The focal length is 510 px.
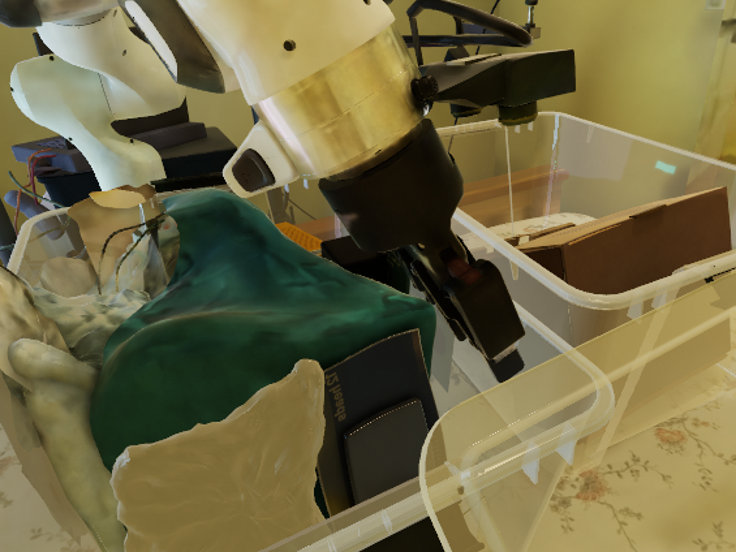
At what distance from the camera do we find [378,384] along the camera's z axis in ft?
1.510

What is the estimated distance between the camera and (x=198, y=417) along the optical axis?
0.415 meters

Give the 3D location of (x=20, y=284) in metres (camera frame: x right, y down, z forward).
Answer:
(-0.279, 0.007, 0.430)

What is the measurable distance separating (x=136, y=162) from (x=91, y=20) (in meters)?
0.251

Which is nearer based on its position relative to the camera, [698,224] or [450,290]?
[450,290]

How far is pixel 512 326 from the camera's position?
28.0cm

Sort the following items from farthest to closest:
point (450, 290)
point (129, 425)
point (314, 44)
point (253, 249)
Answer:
point (253, 249), point (129, 425), point (450, 290), point (314, 44)

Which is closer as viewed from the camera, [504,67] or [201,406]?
[504,67]

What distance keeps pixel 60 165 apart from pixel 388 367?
1042 millimetres

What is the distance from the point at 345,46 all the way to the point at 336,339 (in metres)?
0.256

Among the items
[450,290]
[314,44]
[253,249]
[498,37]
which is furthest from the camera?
[253,249]

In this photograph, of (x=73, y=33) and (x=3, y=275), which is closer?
(x=3, y=275)

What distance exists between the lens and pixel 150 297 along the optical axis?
56.1cm

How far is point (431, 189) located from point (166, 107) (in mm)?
778

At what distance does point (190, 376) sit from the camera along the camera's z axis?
0.397 meters

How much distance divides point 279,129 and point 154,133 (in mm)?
1168

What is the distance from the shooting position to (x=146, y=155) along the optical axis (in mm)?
914

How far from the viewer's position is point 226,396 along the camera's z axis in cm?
41.1

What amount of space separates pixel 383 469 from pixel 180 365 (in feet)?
0.676

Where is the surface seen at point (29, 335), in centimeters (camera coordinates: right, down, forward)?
(-26.7, 4.7, 42.3)

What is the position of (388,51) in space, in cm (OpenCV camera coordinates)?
(1.0, -10.7, 24.0)

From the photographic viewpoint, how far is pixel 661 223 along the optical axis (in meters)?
0.549

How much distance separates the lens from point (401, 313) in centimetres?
46.5
